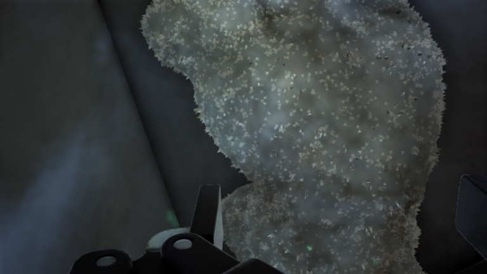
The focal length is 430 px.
[request] In camera terms, does the TCP go up or down to point at the spot at pixel <452, 235>?
[reply] Down, in its own frame.
[request] Hand frame: the spot at pixel <105, 200>'s up/down offset from the tool axis?
[reply] The spot at pixel <105, 200> is 0.6 inches down.
[request] In the wrist camera image, what side-to-side and up-down translation aligns the tool tip with the spot at pixel <446, 91>?
[reply] That's 2.2 inches to the right and 1.3 inches up.
[request] How far should you strafe to line up with the spot at pixel <105, 200>?
[reply] Probably 3.8 inches to the left.
[request] Sideways move to line up with the spot at pixel <452, 235>, please.
[reply] For the spot at pixel <452, 235>: 3.0 inches to the right.
[request] How far to go forward till I'm level with the spot at pixel <446, 91>?
[reply] 1.3 inches along the approach axis.
